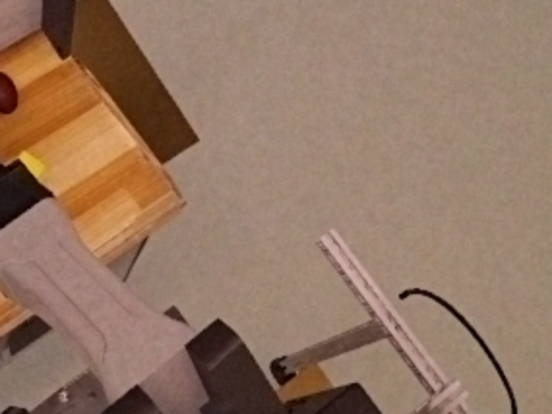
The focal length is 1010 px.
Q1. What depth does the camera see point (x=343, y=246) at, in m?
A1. Roughly 1.09 metres.

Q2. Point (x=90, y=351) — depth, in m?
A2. Roughly 0.60 metres.

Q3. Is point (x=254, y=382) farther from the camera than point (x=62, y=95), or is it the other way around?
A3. Point (x=62, y=95).

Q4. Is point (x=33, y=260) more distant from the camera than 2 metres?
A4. No.

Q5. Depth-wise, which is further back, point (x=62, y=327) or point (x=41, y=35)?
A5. Point (x=41, y=35).

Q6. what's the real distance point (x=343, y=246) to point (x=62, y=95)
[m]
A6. Roughly 0.34 metres.

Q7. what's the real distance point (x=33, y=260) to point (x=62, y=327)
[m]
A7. Roughly 0.06 metres.

